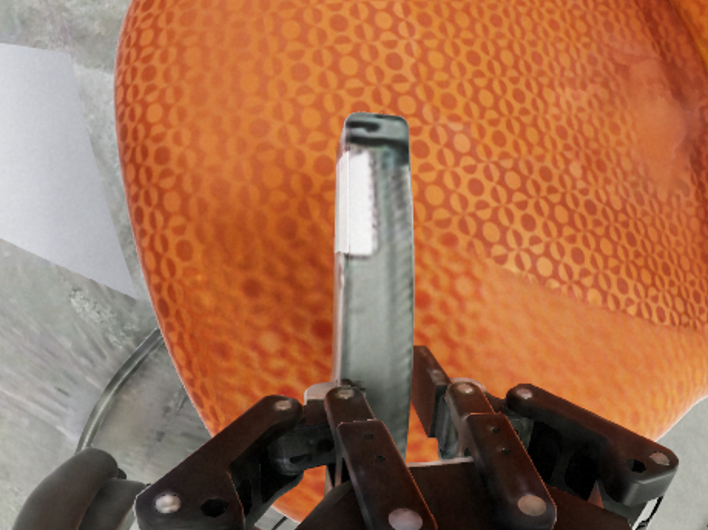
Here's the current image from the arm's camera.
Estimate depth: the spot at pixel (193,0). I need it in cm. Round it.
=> 23 centimetres
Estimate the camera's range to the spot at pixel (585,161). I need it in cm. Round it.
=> 29 centimetres
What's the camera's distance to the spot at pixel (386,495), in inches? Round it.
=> 3 inches
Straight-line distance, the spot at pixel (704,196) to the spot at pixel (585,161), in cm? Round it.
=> 14 centimetres
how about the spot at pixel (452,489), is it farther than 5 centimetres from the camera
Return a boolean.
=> true
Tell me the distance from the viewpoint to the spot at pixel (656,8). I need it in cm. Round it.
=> 28 centimetres
